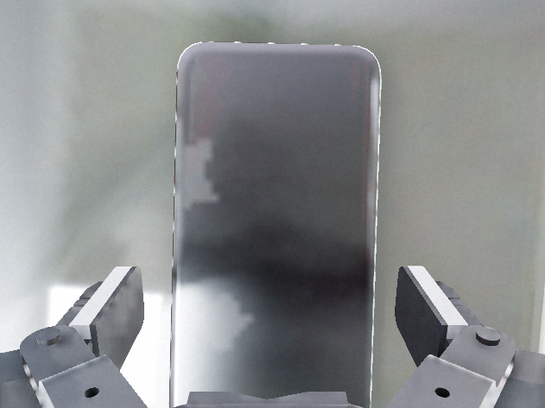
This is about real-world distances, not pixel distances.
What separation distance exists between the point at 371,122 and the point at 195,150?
67 millimetres

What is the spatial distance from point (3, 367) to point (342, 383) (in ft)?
0.377

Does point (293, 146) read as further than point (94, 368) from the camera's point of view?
Yes

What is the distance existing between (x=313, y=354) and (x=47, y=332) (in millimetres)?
98

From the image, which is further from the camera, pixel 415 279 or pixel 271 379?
pixel 271 379

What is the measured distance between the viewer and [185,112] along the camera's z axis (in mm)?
164

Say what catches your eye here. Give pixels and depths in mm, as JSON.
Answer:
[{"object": "black rectangular slab", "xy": [248, 109], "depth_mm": 164}]

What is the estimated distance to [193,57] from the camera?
0.537ft

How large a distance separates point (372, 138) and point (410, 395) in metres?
0.107

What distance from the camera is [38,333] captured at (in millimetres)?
102

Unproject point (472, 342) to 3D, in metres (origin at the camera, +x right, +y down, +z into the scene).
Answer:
(0.045, 0.032, 0.098)

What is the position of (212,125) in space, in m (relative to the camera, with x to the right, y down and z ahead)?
(-0.023, -0.030, 0.164)

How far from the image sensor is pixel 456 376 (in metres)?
0.080

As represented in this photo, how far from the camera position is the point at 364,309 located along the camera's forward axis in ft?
0.541

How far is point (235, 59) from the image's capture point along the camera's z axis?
164mm

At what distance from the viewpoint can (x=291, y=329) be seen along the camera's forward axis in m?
0.165

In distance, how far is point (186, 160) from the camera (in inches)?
6.47
